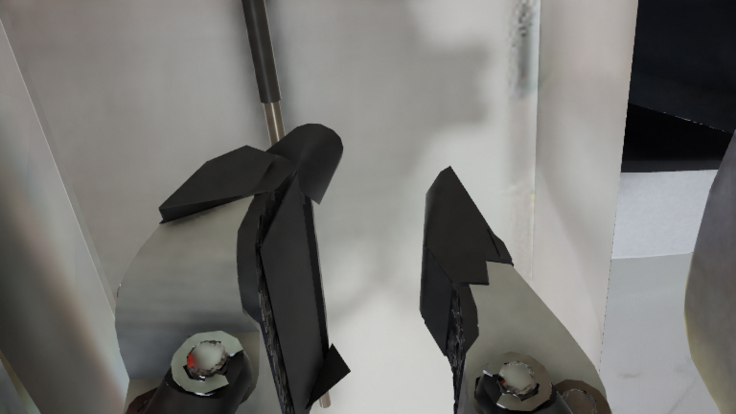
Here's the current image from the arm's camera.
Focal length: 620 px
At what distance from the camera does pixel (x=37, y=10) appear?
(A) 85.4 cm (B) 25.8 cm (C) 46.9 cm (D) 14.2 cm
D
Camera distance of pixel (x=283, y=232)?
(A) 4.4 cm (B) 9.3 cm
B
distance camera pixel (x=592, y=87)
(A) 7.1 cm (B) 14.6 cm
B
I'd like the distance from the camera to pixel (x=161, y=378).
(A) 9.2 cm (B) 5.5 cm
A
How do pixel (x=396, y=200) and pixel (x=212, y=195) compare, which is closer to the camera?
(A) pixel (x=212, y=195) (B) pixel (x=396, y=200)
A
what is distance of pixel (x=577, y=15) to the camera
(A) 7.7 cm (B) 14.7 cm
B
